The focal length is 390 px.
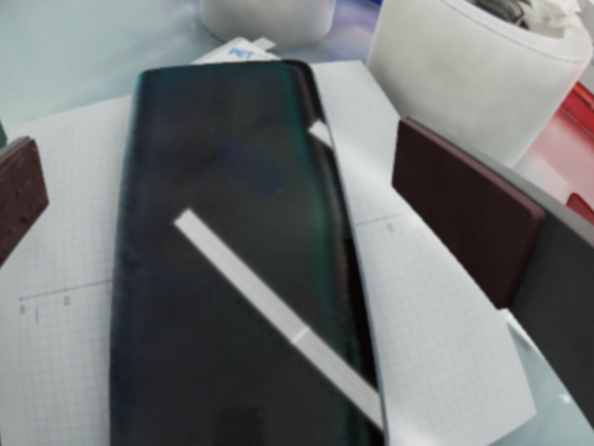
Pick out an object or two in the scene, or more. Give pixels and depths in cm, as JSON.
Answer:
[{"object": "black phone", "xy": [236, 309], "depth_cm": 10.4}]

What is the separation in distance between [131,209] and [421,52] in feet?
0.45

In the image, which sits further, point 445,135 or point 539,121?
point 539,121

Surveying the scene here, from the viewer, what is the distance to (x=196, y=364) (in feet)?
0.31

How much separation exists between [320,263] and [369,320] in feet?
0.07

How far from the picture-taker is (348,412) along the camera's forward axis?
94 millimetres

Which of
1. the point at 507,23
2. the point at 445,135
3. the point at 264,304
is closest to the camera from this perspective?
the point at 445,135

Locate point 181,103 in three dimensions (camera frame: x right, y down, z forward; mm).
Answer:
(-43, -46, 140)

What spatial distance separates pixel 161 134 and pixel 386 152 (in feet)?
0.30

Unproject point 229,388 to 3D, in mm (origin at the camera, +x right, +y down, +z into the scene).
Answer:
(-16, 42, 93)

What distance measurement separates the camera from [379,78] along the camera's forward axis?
193 mm

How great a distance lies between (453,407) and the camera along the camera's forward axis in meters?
0.11

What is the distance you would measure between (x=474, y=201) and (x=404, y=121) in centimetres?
3.6

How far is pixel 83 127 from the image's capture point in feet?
0.50

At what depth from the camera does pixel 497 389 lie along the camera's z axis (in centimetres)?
11.8

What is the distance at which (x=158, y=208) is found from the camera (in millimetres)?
117

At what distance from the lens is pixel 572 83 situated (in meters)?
0.14
